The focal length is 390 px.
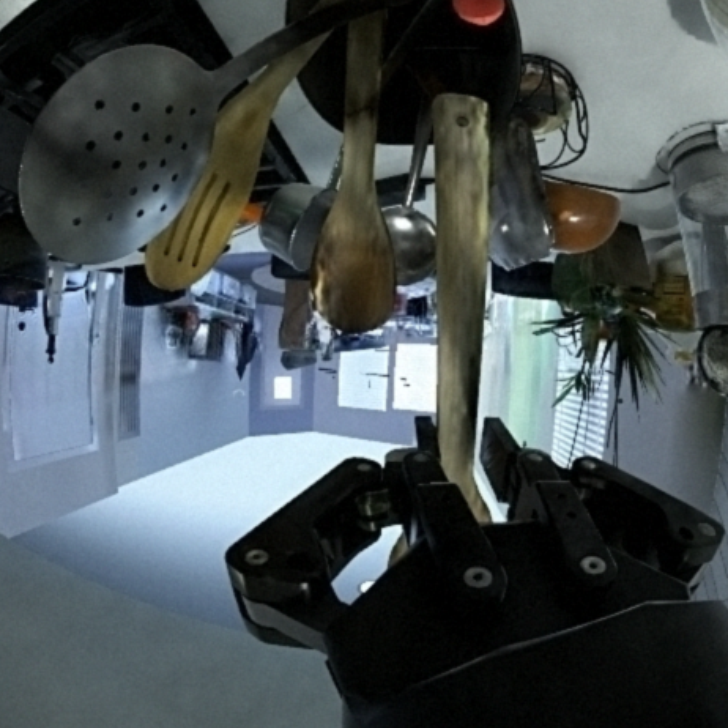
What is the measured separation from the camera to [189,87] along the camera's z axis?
0.105 metres

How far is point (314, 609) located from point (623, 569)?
0.071 meters

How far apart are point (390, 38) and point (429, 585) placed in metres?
0.305

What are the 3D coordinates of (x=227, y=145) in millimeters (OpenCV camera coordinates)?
(-68, -106, 161)

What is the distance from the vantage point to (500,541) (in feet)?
0.269

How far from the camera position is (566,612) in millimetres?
57

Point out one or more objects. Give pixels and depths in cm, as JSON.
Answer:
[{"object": "light wooden spatula", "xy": [465, 254], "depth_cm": 15.6}, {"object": "wooden spoon", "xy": [367, 271], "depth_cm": 26.1}, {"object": "cast iron grate", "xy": [172, 18], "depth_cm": 21.2}, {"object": "metal skimmer", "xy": [126, 76], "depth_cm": 8.1}, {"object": "potted plant", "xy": [612, 273], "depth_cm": 57.5}]

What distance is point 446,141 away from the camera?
0.504 feet

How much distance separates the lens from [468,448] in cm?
16.1

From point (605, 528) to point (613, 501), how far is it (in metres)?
0.011

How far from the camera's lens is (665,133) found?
1.011 ft

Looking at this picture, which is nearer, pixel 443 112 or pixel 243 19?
pixel 443 112

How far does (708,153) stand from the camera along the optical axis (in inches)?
10.73

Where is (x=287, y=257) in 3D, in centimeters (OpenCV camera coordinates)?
(-5.4, -7.4, 26.1)

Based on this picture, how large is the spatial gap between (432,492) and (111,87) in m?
0.152

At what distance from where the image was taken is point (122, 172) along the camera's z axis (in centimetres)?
10.3

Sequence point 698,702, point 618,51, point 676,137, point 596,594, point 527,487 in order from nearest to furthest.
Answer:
point 698,702 < point 596,594 < point 527,487 < point 618,51 < point 676,137
